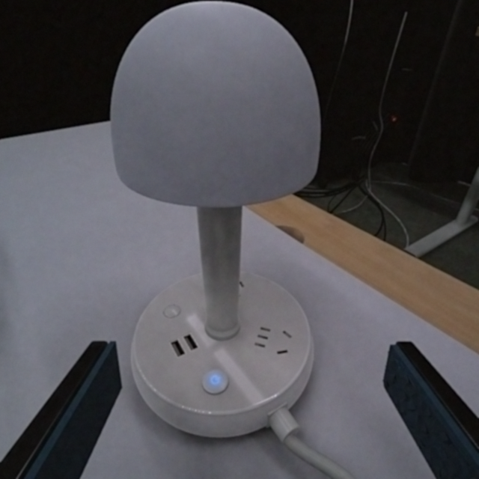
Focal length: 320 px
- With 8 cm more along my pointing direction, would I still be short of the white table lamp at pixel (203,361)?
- nope
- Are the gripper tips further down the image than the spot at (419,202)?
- Yep.
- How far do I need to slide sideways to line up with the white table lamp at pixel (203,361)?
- From here, 2.5 cm left.
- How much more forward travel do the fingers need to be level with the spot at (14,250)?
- 21.5 cm or so.
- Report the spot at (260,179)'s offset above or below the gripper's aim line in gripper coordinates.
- It's 6.4 cm up.
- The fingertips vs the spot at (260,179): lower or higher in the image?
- In the image, the fingertips appear lower than the spot at (260,179).
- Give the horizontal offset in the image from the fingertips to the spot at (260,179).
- I'd say 0.3 cm right.
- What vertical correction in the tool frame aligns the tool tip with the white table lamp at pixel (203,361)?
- It's 4.8 cm down in the gripper's frame.
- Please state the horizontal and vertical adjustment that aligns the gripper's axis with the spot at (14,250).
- Move the gripper 23.4 cm left and 3.4 cm down.
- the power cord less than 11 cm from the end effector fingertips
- yep
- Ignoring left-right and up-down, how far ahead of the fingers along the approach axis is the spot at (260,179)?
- Roughly 1.4 cm.
